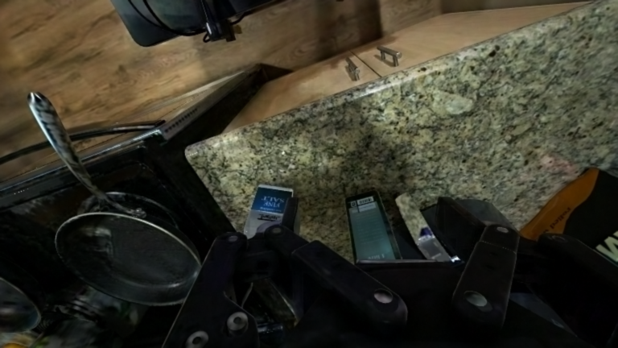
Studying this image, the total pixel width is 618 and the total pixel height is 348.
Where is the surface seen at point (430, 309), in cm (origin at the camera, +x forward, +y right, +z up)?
(7.2, 3.6, -4.0)

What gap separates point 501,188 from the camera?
489 millimetres

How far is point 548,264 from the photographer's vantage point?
0.10m

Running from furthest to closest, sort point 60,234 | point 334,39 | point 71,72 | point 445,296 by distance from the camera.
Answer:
point 71,72 > point 334,39 > point 60,234 > point 445,296

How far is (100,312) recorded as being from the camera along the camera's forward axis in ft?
2.24

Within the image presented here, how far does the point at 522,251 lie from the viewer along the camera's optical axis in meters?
0.10

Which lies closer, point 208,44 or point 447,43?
point 447,43

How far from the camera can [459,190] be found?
0.49m

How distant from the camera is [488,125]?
42.2 cm

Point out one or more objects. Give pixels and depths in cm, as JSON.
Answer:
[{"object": "frying pan", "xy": [117, 244], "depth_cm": 50.6}]

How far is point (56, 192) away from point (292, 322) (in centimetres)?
64.8

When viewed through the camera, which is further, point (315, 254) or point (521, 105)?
point (521, 105)

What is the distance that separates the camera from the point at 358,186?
1.630 ft

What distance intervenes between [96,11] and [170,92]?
1.433 ft

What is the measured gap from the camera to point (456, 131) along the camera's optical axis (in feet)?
1.41

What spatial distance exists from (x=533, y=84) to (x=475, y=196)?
8.66 inches

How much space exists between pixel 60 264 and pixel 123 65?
1093 mm

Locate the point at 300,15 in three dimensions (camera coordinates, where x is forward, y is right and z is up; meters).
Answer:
(1.124, -0.039, 0.726)
